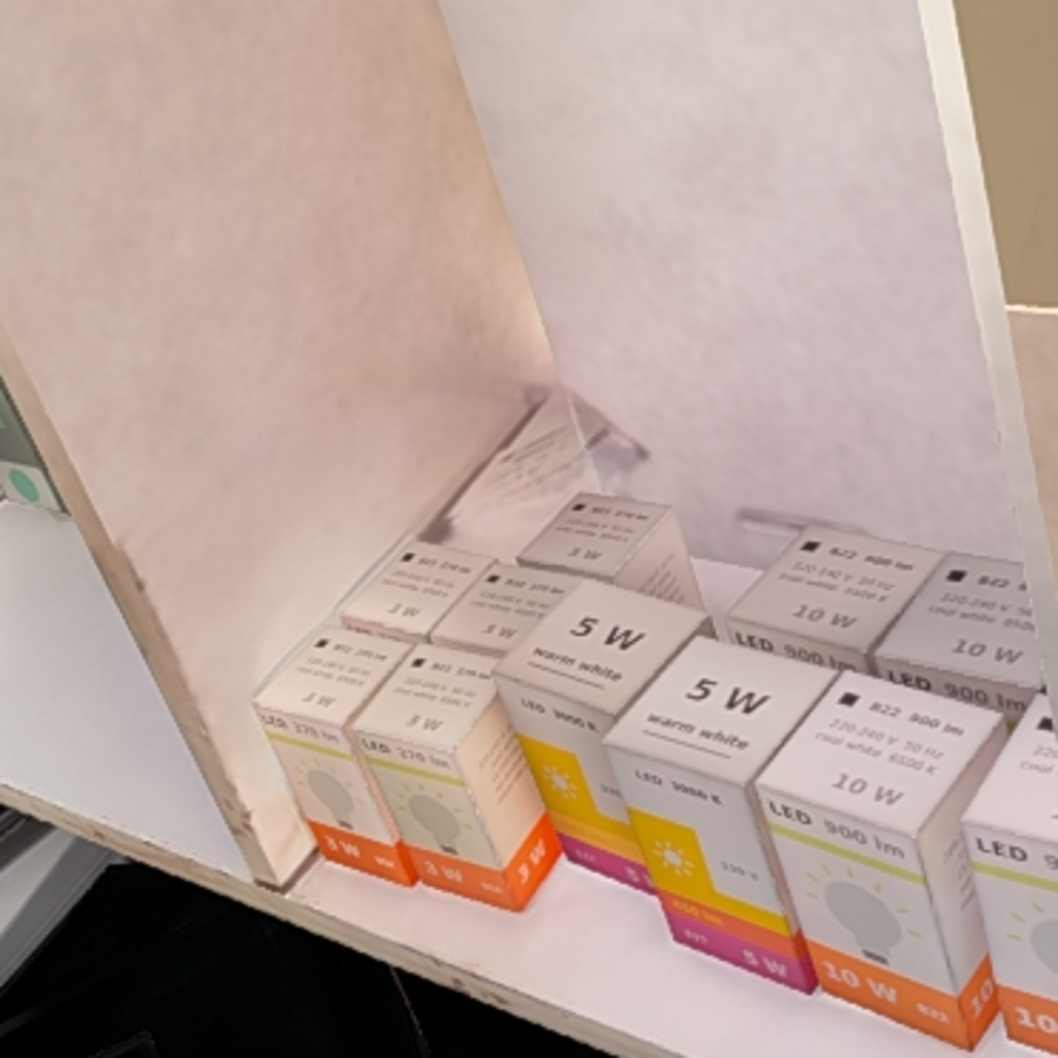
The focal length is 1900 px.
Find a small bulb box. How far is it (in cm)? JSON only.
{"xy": [343, 665], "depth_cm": 80.1}
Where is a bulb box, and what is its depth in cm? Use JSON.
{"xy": [740, 879], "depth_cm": 68.6}
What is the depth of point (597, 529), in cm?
82.5
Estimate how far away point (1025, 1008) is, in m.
0.644
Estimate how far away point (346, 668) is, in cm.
79.9
